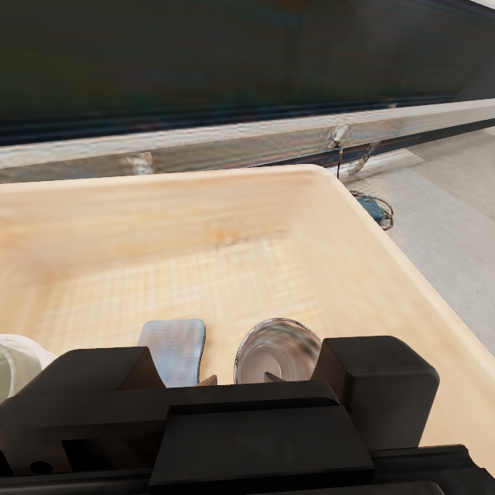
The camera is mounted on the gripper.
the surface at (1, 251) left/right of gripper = left
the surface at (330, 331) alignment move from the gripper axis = right by 11.9 centimetres / down by 4.4 centimetres
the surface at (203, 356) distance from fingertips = 9.6 centimetres
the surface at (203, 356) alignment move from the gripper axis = left by 4.3 centimetres / down by 4.9 centimetres
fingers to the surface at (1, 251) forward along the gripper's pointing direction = 9.1 centimetres
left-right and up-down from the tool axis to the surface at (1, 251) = left by 24.6 centimetres / up by 7.3 centimetres
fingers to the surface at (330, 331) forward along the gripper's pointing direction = 9.7 centimetres
